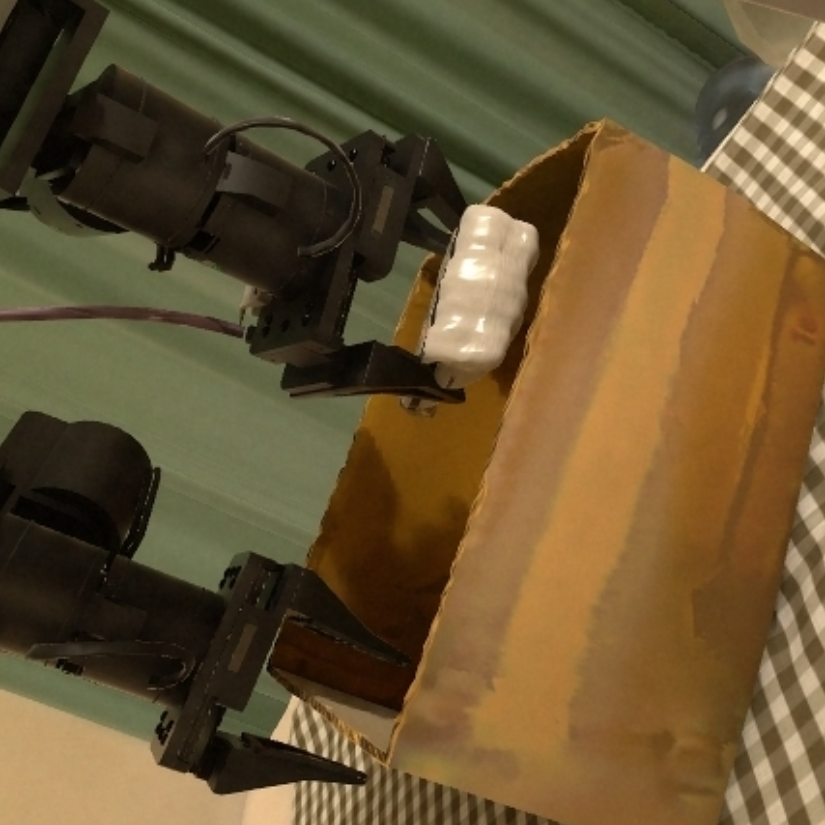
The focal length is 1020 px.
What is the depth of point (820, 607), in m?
0.428
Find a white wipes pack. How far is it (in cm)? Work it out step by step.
Pixel: (497, 304)
Opposite edges: (452, 388), (506, 214)
Size in the image = √((506 − 452)² + (388 − 214)²) = 182 px
Real size ≈ 8.4 cm
Depth = focal length × real size / size in the image = 1020 × 8.4 / 182 = 47.1 cm
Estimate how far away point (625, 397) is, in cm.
42.5
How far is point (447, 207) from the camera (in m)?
0.480
